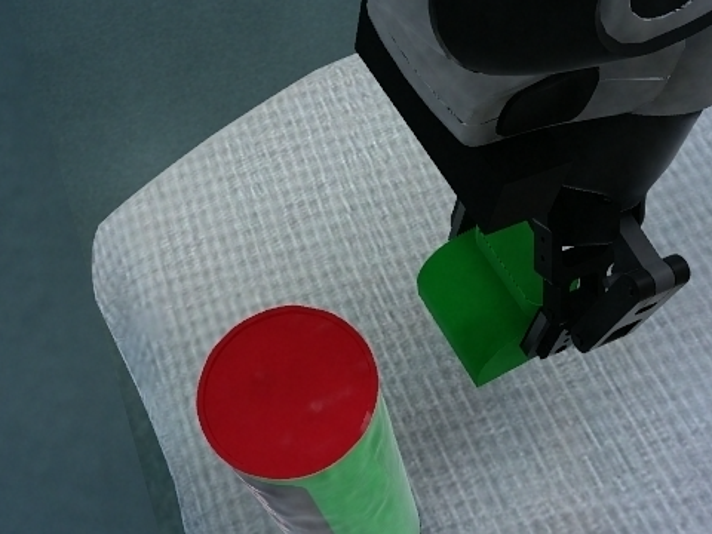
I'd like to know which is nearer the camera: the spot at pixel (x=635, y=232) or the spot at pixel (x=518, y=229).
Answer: the spot at pixel (x=635, y=232)
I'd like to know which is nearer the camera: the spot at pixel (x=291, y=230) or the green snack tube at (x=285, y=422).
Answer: the green snack tube at (x=285, y=422)
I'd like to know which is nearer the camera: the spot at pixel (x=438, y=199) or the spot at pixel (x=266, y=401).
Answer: the spot at pixel (x=266, y=401)
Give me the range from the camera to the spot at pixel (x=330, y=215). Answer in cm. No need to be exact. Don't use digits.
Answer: sixty-one centimetres
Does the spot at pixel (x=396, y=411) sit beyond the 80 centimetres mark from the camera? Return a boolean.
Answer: false
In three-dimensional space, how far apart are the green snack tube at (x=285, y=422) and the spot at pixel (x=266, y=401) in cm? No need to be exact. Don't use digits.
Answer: one centimetre
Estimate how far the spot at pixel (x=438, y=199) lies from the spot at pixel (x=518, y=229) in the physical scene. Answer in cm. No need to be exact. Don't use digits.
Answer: seventeen centimetres
